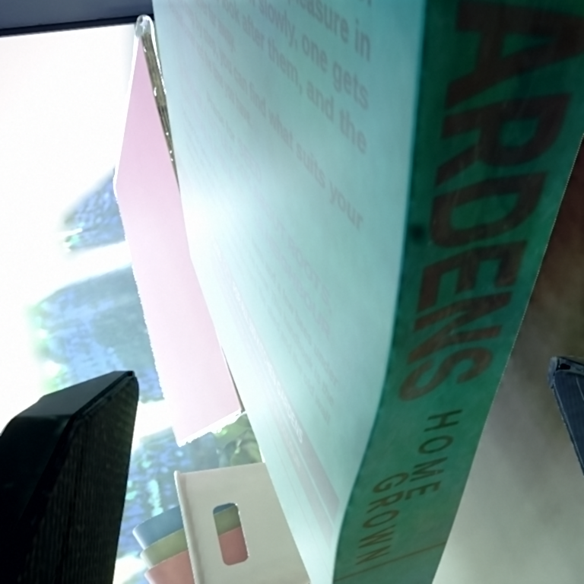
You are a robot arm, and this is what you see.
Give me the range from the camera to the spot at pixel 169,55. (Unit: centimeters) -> 20.7
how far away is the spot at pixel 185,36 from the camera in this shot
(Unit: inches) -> 6.8
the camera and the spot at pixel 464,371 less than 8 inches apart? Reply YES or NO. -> YES
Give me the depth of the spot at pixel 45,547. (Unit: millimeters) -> 59
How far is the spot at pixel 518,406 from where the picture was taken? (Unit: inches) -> 6.4
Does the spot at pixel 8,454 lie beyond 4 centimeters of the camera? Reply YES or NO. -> YES
